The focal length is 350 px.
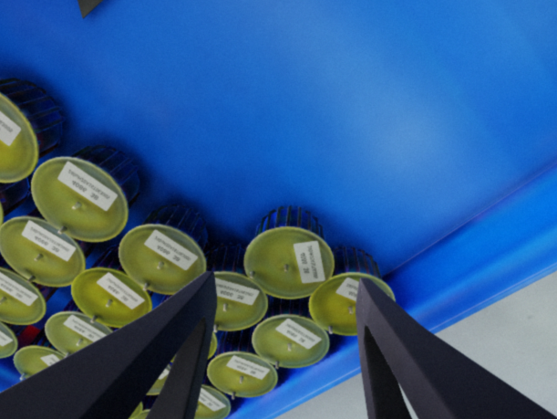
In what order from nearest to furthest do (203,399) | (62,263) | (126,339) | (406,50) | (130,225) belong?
(126,339)
(406,50)
(62,263)
(130,225)
(203,399)

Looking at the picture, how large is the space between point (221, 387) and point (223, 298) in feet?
0.213

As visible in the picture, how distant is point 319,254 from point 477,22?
95 mm

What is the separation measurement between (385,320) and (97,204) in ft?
0.353

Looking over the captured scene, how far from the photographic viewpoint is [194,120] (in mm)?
138

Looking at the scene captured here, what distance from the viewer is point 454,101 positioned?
0.426 feet

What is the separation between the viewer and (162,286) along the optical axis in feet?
0.486

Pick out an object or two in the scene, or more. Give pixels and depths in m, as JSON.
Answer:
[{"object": "coil", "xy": [293, 254], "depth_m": 0.136}]

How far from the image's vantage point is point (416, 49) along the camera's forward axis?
0.122 metres

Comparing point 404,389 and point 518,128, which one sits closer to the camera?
point 404,389

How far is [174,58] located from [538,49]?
0.414ft

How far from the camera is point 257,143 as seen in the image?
0.465ft

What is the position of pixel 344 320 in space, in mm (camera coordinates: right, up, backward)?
(29, -48, -152)

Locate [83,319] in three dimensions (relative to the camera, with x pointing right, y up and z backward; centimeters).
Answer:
(-9.1, -5.1, -16.1)

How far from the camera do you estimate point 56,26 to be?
124mm

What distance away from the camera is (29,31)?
12.5cm

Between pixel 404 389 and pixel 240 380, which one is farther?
pixel 240 380

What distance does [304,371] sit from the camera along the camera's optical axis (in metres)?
0.172
